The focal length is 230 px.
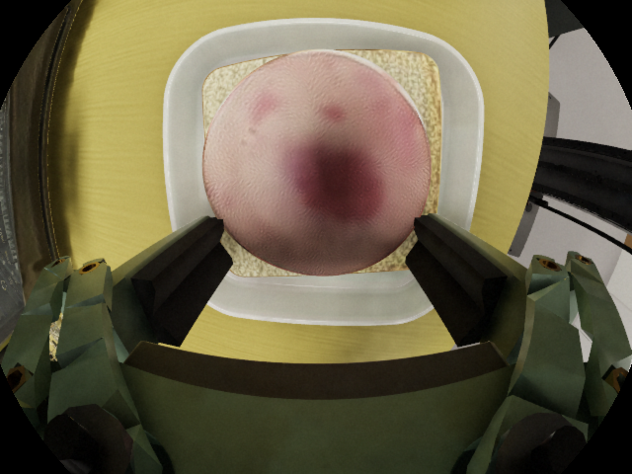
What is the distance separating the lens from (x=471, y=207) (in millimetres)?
96

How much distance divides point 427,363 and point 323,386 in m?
0.01

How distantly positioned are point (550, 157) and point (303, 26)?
0.64m

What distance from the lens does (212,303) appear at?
123 millimetres

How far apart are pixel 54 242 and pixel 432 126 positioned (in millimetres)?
300

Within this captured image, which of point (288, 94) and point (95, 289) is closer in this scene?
point (95, 289)

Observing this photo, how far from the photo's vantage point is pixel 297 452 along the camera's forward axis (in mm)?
14

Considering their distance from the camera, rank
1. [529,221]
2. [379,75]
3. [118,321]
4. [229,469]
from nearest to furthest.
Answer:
[229,469], [118,321], [379,75], [529,221]

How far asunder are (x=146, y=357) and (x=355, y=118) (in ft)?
0.27

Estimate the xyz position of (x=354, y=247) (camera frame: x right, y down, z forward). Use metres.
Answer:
(0.015, 0.004, 0.089)

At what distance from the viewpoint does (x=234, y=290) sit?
0.13m

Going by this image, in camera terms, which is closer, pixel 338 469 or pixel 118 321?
pixel 338 469

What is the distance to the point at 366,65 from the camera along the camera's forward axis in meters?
0.06

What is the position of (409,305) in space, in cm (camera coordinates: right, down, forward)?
(5.5, 4.0, 12.6)

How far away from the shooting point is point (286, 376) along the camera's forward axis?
2.3 centimetres

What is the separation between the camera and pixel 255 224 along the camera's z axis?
8.7cm

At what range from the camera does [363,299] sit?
13.2 centimetres
